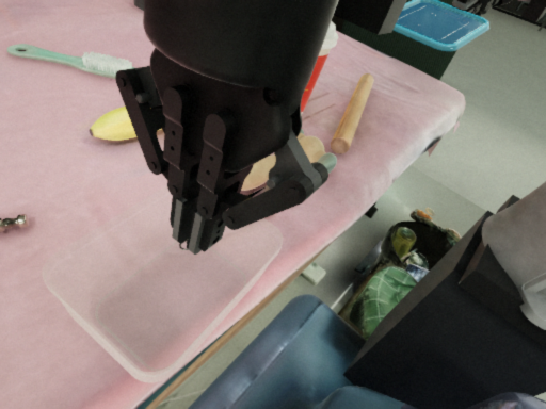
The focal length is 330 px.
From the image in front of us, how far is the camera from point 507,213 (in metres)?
0.350

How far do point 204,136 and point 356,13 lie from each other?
0.097m

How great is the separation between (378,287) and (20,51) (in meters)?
0.779

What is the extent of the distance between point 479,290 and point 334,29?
33.4cm

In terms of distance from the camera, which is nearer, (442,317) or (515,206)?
(515,206)

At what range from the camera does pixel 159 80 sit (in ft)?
0.550

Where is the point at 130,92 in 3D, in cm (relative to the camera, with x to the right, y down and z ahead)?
(-7.7, -6.1, 18.1)

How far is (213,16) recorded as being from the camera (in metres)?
0.109

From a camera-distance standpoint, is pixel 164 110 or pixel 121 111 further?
pixel 121 111

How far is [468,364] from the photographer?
39.2 cm

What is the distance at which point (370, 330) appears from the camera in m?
0.697

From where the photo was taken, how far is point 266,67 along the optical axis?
0.400 ft

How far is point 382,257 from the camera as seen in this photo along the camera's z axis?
1024 mm

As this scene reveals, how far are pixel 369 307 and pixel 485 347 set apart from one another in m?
0.377

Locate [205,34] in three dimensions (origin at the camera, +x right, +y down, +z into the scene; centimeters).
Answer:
(-2.3, -5.7, 11.3)

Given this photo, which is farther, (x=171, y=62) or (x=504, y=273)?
(x=504, y=273)

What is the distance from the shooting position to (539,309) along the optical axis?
0.965 feet
